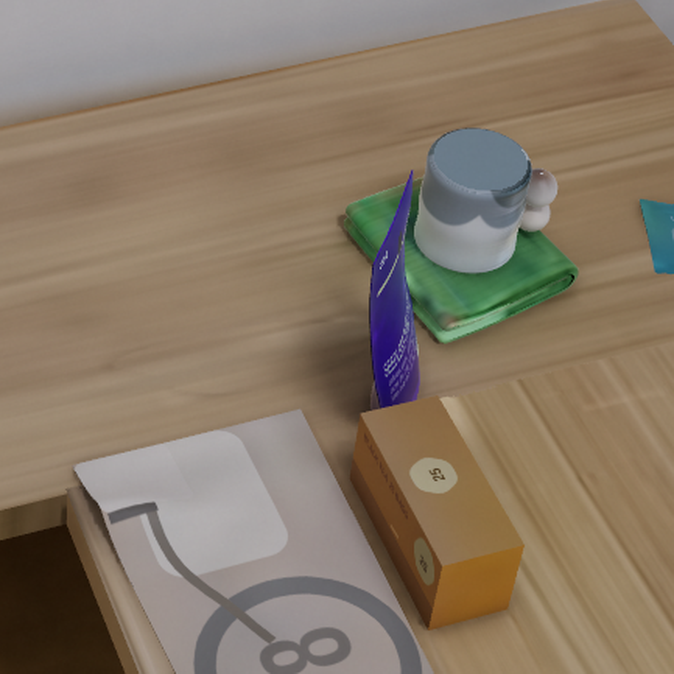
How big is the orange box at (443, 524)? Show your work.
Actual size ≈ 17.4 cm
Edge pixels: (383, 407), (490, 614)
Apparent size = √((490 - 383)² + (614 - 407)²) = 233 px
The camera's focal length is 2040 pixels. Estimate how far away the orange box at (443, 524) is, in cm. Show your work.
Distance from the camera = focal length × actual size / apparent size = 2040 × 17.4 / 233 = 152.3 cm
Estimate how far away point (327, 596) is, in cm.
153.8
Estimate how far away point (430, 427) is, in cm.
156.8
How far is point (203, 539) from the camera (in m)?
1.570
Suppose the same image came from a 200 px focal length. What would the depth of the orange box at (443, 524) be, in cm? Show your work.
Distance from the camera = focal length × actual size / apparent size = 200 × 17.4 / 233 = 14.9 cm
